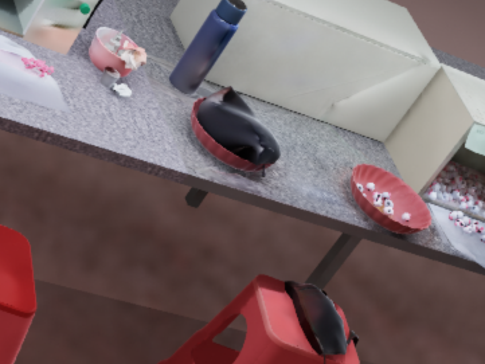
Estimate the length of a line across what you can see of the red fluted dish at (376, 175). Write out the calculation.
Real span ≈ 24.4 cm
Edge pixels: (352, 170), (422, 229)
Span in pixels = √((422 − 352)² + (229 − 170)²) = 92 px
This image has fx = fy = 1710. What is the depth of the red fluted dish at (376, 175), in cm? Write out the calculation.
Depth = focal length × real span / span in pixels = 1710 × 24.4 / 92 = 453.5 cm
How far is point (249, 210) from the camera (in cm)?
573.4
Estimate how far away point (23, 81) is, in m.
3.992
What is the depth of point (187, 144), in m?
4.215
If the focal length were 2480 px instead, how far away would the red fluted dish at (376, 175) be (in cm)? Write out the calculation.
Depth = focal length × real span / span in pixels = 2480 × 24.4 / 92 = 657.7 cm
